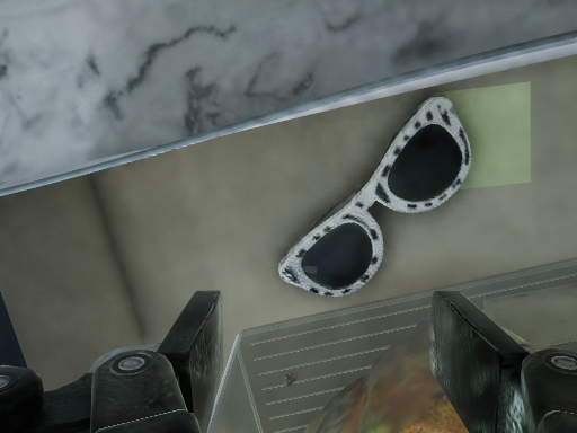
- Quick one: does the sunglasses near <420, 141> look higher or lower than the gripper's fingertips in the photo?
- Higher.
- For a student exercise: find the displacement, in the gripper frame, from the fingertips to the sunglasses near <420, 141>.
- Right by 0.053 meters, up by 0.047 meters, forward by 0.107 meters.
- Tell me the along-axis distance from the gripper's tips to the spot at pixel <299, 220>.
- 0.128 meters.
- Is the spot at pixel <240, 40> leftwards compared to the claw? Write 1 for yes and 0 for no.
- 1
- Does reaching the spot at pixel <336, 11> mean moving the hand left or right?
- Right.
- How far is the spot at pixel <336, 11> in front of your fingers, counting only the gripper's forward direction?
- 0.126 meters.
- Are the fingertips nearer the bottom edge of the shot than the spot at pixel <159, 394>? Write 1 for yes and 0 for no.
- 0.
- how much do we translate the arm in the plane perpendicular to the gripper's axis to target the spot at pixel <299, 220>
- Left by 0.004 meters, up by 0.004 meters.
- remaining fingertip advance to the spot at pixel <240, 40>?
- 0.127 meters.
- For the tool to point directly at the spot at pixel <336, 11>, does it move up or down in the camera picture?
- Up.
